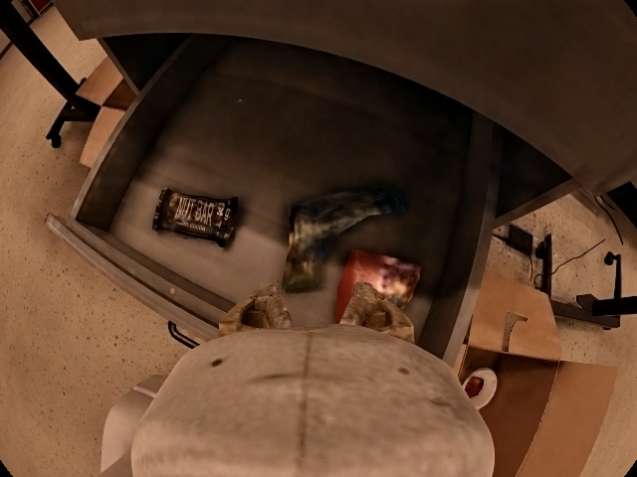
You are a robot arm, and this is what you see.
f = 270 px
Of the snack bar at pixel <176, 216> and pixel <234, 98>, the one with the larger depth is pixel <234, 98>.
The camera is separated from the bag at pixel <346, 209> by 13 inches.
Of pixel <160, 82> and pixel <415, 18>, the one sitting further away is pixel <160, 82>.
